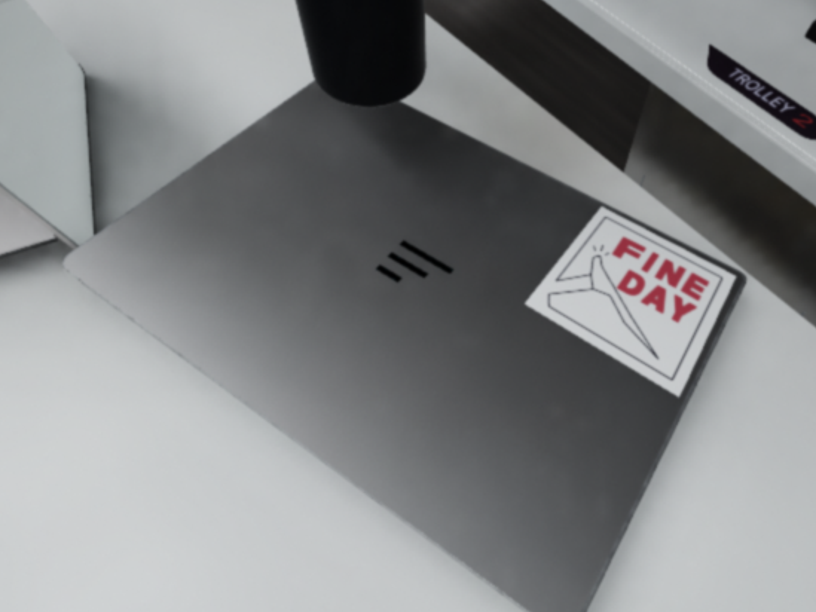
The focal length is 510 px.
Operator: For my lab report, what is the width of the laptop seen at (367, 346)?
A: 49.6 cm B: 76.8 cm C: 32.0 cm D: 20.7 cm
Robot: C: 32.0 cm
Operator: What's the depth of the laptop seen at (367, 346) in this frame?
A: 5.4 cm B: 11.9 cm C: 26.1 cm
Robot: C: 26.1 cm
